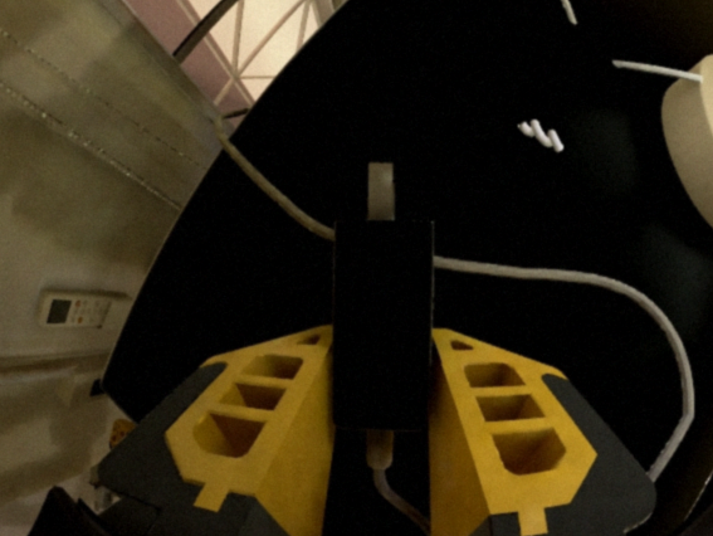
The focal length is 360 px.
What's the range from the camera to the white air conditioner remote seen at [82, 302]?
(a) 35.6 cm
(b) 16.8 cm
a
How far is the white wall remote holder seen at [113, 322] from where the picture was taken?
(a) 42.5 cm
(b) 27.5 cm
a
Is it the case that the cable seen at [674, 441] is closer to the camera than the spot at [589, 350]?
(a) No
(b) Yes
b
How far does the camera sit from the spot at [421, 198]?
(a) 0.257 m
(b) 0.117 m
b
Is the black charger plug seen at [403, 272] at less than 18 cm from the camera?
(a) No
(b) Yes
b
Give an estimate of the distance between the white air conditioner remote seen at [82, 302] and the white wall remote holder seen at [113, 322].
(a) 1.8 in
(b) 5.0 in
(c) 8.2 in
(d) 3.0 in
d
